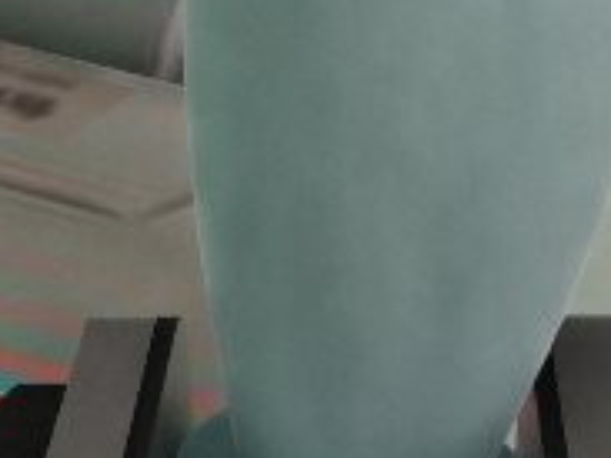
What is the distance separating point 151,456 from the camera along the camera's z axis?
12.7 centimetres

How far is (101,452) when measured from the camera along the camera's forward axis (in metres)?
0.126

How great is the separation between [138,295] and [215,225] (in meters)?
0.101

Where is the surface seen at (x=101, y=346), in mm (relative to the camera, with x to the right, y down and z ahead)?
(-14, 8, 137)

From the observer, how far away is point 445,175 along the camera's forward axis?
11.1cm

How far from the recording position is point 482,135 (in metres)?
0.110

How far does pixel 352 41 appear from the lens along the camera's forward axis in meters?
0.108

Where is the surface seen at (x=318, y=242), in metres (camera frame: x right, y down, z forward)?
(0.001, 0.001, 0.115)

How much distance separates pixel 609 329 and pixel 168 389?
0.032 metres

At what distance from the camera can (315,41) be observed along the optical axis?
10.9cm

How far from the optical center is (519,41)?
0.108m

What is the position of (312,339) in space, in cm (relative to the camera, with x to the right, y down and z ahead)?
(0.0, 0.7, 12.0)

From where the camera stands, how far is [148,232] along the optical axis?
23.4 centimetres

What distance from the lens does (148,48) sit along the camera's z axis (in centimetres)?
26.7
